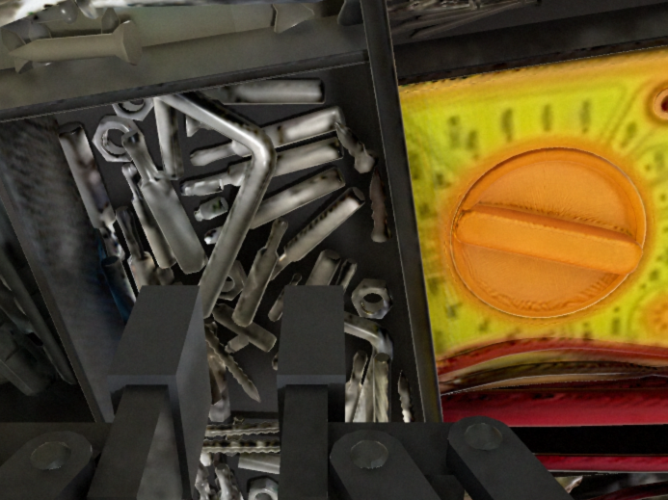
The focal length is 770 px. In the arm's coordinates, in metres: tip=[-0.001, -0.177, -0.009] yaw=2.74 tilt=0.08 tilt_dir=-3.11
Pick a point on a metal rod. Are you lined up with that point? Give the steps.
Metal rod: at (170, 143)
Going straight down, the gripper lands at: (251, 222)
Error right in the image ≈ -0.012 m
Error up in the image ≈ 0.012 m
Image right, in the arm's axes = (cos(yaw), sin(yaw)) = (cos(2.74), sin(2.74)) = (-0.920, 0.391)
Image up, in the arm's axes = (-sin(yaw), cos(yaw)) = (-0.391, -0.920)
Move = error right · image right + error up · image up = -0.012 · (-0.920, 0.391) + 0.012 · (-0.391, -0.920) = (0.006, -0.016) m
New position = tip + move = (-0.001, -0.177) + (0.006, -0.016) = (0.005, -0.193) m
Distance to move = √(0.006² + (-0.016)²) = 0.017 m
Lined up (within 0.02 m)? 0.017 < 0.02, so yes
